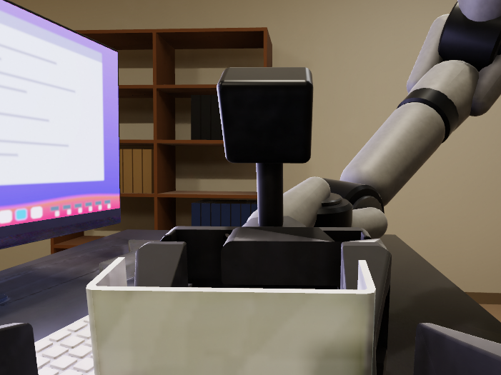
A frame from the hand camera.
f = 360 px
lateral gap from the gripper to the spot at 345,180: Right: 6.9 cm.
finger alignment to the spot at 271,110: Right: 0.6 cm; up: 5.5 cm.
the spot at 345,180 distance along gripper axis: 26.7 cm.
